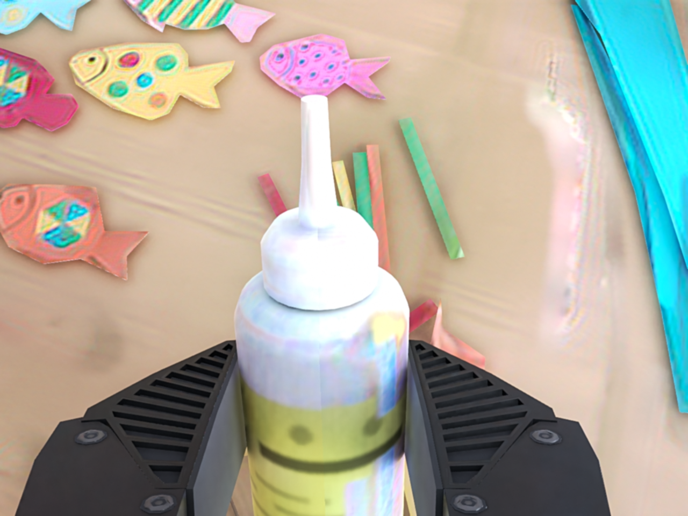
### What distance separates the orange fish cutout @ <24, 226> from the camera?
297 mm

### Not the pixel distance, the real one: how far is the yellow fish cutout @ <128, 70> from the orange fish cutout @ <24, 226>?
84 mm

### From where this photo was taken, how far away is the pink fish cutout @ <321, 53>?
341 mm

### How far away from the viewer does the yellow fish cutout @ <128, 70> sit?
334 mm

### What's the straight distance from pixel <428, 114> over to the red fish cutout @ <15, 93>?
176 mm

